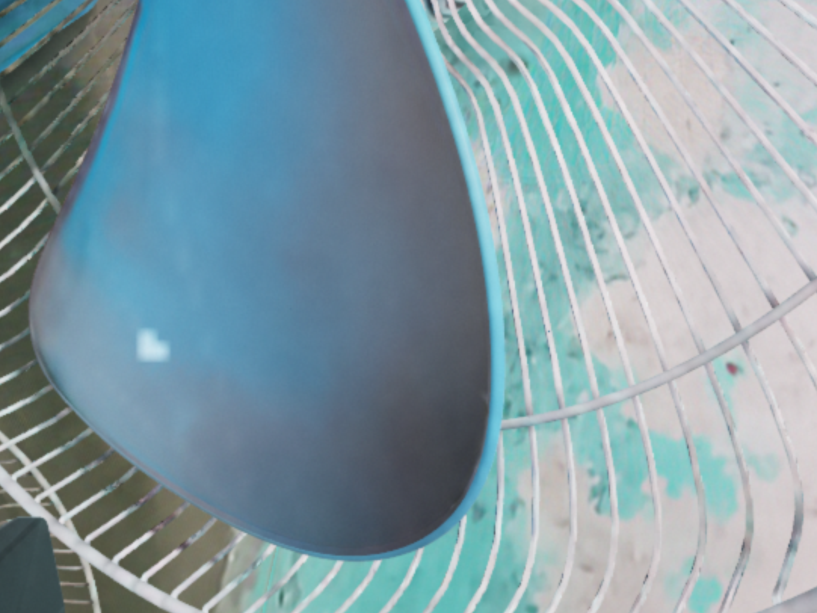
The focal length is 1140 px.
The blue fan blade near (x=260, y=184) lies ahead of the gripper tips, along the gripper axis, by 0.12 m.
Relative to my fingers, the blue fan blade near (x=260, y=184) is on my left.
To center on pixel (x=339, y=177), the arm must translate left.
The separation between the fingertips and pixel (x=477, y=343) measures 0.06 m.
